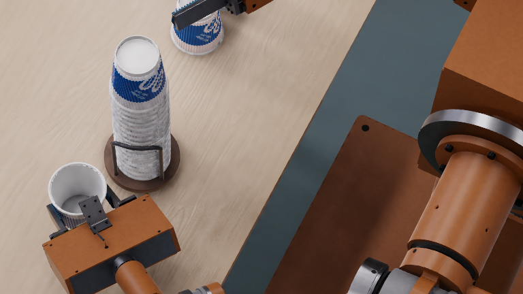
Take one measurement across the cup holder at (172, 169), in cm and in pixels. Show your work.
Actual span: about 10.6 cm
Edge pixels: (104, 163), (179, 162)
Apparent span = sqrt((179 - 104)^2 + (163 - 162)^2) = 75 px
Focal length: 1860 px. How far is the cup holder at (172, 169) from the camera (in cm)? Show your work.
Distance from the camera = focal length * actual span / apparent span = 1860 * 10.6 / 75 = 262.9 cm
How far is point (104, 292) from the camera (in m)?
2.582
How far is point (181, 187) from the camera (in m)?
2.653
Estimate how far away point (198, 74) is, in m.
2.729
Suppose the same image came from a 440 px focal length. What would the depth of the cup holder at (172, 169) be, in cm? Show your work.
Distance from the camera = focal length * actual span / apparent span = 440 * 10.6 / 75 = 62.2 cm
